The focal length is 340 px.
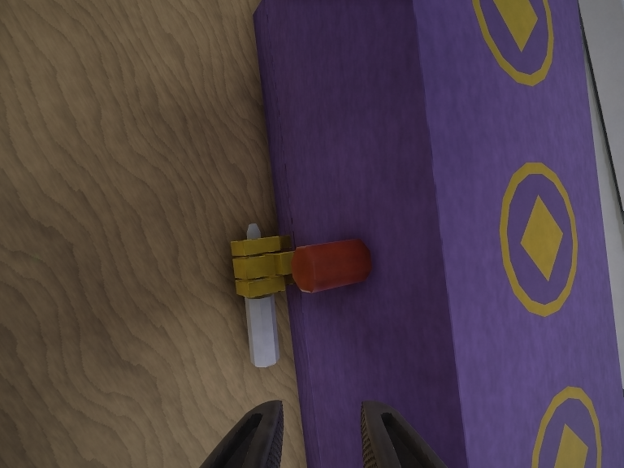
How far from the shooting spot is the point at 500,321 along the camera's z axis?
0.102 metres

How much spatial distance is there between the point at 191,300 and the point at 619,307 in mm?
705

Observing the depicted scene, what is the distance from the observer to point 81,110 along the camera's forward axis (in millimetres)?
133

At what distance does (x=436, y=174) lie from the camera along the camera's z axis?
3.58 inches

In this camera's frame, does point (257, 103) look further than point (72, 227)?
Yes

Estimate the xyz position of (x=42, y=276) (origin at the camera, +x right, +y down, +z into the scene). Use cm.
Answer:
(-9.9, 1.6, 12.4)

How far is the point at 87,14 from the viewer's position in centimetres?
13.6

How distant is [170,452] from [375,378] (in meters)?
0.095

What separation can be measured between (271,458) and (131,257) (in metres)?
0.104

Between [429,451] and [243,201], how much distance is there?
0.426 ft

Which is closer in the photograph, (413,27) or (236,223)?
(413,27)

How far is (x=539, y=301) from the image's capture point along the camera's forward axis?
116 millimetres

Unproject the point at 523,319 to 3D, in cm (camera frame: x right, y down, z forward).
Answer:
(6.9, 2.8, 10.9)

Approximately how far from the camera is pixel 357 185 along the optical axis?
4.64 inches

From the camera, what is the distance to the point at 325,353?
0.485 feet

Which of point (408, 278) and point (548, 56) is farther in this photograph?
point (548, 56)

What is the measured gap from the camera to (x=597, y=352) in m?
0.137
